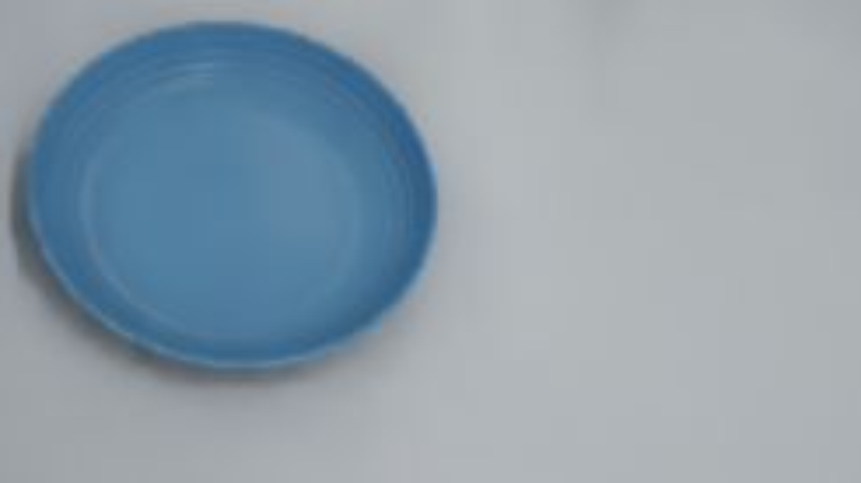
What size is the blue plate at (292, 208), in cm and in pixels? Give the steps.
True size ≈ 19.9 cm
Opposite edges: (24, 194), (436, 194)
Size in the image = 436 - 24 = 412 px
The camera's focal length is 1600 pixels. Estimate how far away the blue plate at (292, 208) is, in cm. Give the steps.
Depth = focal length * true size / size in the image = 1600 * 19.9 / 412 = 77.3 cm
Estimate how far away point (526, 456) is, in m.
0.759
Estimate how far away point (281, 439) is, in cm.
74.0
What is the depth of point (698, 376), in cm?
80.0
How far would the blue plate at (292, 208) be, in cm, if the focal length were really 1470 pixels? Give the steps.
Depth = focal length * true size / size in the image = 1470 * 19.9 / 412 = 71.0 cm
